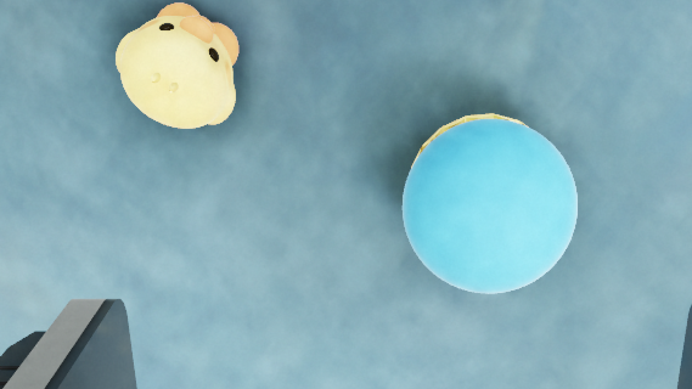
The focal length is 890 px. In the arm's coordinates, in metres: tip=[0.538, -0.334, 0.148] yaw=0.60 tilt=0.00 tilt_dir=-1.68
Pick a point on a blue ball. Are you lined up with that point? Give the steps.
Blue ball: pixel (507, 209)
Going straight down, the gripper lands at: (399, 112)
Gap right in the image ≈ 0.029 m
Gap up in the image ≈ -0.013 m
Image right, in the arm's axes = (cos(yaw), sin(yaw)) = (cos(0.60), sin(0.60)) = (0.825, 0.565)
Image up, in the arm's axes = (-sin(yaw), cos(yaw)) = (-0.565, 0.825)
Move = gap right * image right + gap up * image up = 0.029 * (0.825, 0.565) + (-0.013) * (-0.565, 0.825) = (0.031, 0.006) m
New position = tip + move = (0.538, -0.334) + (0.031, 0.006) = (0.569, -0.328) m
Distance to move = sqrt(0.031^2 + 0.006^2) = 0.032 m
Lined up (within 0.02 m)? 0.032 >= 0.02, so no
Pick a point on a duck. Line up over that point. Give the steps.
Duck: pixel (192, 94)
Going straight down, the gripper lands at: (399, 112)
Gap right in the image ≈ -0.058 m
Gap up in the image ≈ 0.012 m
Image right, in the arm's axes = (cos(yaw), sin(yaw)) = (cos(0.60), sin(0.60)) = (0.825, 0.565)
Image up, in the arm's axes = (-sin(yaw), cos(yaw)) = (-0.565, 0.825)
Move = gap right * image right + gap up * image up = -0.058 * (0.825, 0.565) + 0.012 * (-0.565, 0.825) = (-0.055, -0.023) m
New position = tip + move = (0.538, -0.334) + (-0.055, -0.023) = (0.483, -0.357) m
Distance to move = sqrt((-0.055)^2 + (-0.023)^2) = 0.060 m
Lined up before moving (within 0.02 m)? 0.060 >= 0.02, so no
